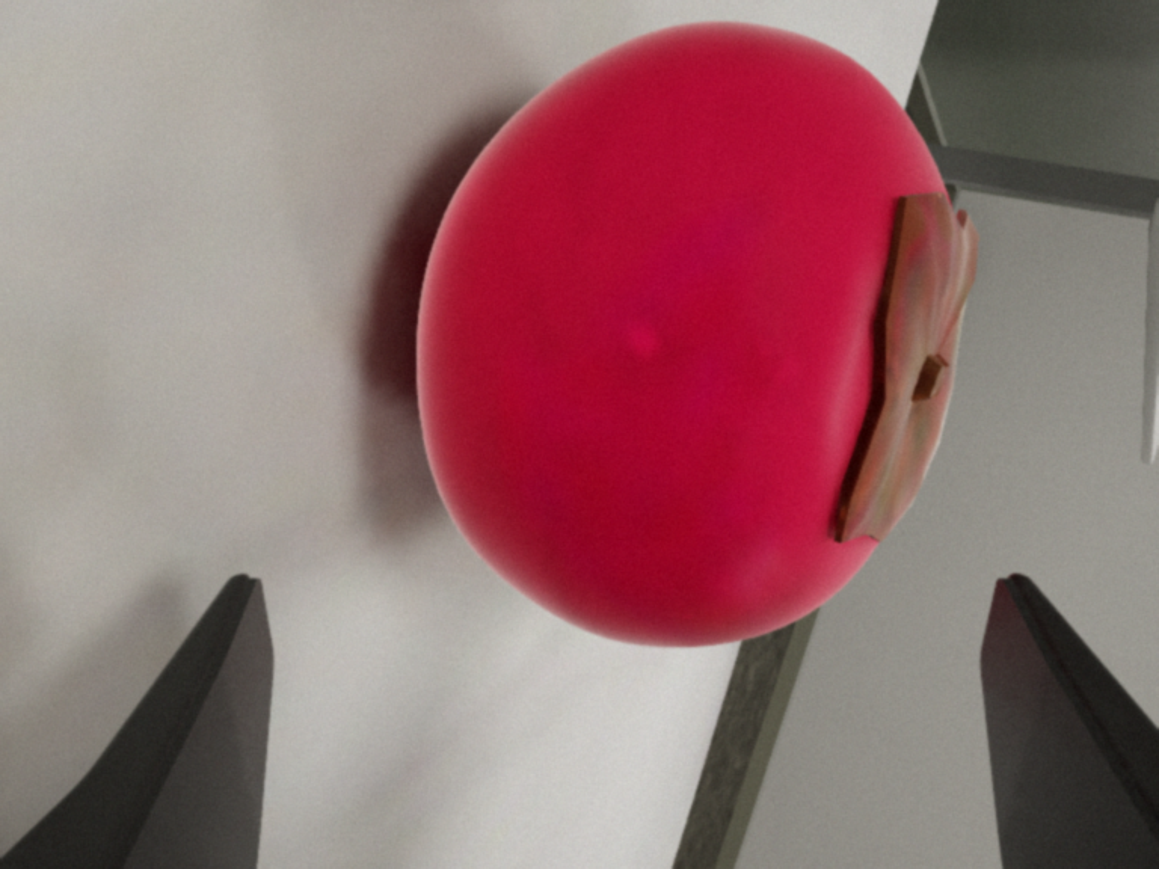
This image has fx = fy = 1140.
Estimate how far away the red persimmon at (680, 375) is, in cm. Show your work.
Real size ≈ 7.3 cm
Opposite edges: (627, 643), (750, 22)
Size in pixels = √((750 - 627)² + (643 - 22)²) = 633 px
Distance = focal length × real size / size in pixels = 1140 × 7.3 / 633 = 13.1 cm
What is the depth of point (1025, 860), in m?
0.109
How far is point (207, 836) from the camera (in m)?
0.101
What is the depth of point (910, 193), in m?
0.130
